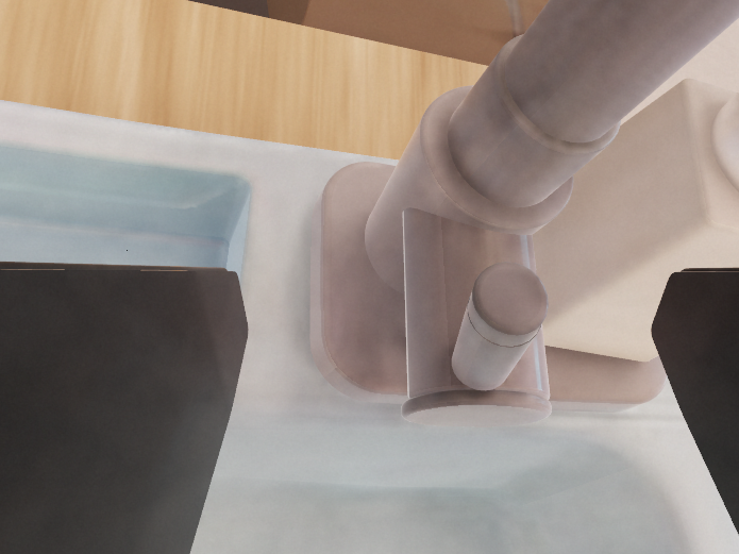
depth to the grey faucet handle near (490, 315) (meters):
0.07
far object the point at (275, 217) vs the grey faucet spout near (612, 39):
point at (275, 217)
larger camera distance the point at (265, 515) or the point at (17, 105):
point at (265, 515)
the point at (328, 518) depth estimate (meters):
0.19
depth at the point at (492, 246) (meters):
0.11
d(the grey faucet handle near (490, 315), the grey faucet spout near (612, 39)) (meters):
0.04
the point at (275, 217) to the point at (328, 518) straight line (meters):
0.09
